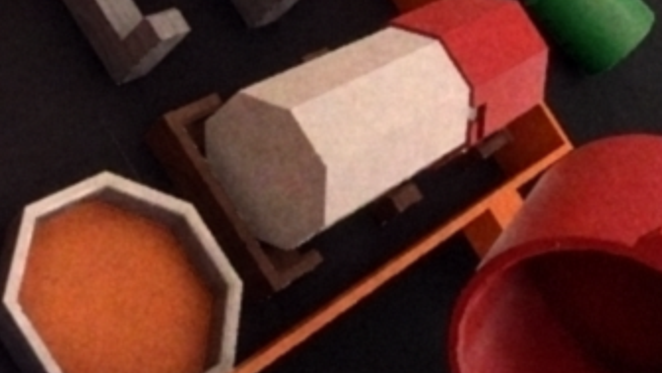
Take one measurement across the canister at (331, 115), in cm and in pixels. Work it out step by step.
Physical size: about 4.6 cm
Edge pixels: (301, 65), (379, 194)
Apparent size = sqrt((379 - 301)^2 + (194 - 65)^2) = 151 px
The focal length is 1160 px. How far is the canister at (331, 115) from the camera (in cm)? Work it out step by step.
Depth = focal length * physical size / apparent size = 1160 * 4.6 / 151 = 35.3 cm
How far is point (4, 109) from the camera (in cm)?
32.5
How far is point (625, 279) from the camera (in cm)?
23.6
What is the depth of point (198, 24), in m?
0.387
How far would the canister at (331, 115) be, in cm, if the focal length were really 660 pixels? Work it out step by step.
Depth = focal length * physical size / apparent size = 660 * 4.6 / 151 = 20.1 cm
